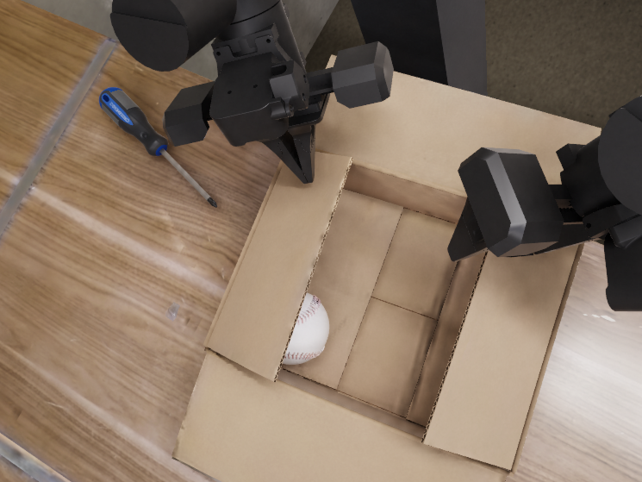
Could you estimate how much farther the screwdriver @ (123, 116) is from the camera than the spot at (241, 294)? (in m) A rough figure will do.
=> ~0.19 metres
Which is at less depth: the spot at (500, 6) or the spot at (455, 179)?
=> the spot at (455, 179)
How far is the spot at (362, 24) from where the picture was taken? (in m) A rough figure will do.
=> ~0.98 metres
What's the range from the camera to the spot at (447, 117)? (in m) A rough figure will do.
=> ~0.61 metres
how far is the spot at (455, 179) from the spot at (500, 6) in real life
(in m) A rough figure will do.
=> ~1.28 metres
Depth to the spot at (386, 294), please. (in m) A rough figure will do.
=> ~0.68 metres
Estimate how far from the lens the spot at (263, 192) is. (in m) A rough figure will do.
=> ~0.75 metres
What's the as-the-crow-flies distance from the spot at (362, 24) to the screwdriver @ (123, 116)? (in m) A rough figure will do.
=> ~0.40 metres
